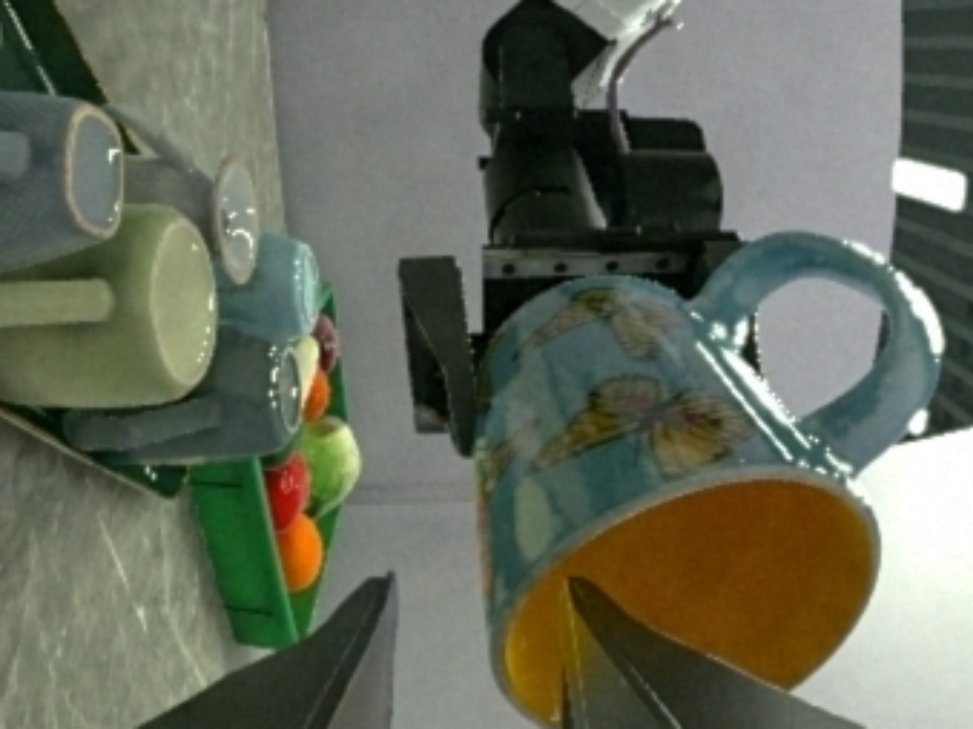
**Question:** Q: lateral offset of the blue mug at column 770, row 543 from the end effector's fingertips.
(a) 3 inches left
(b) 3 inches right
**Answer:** b

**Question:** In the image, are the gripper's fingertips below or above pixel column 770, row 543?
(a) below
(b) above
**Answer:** a

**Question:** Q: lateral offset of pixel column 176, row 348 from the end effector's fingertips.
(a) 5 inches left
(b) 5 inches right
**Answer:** a

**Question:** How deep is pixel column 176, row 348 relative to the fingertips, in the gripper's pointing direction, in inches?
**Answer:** 5 inches.

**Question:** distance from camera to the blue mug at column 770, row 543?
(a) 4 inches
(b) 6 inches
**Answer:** b

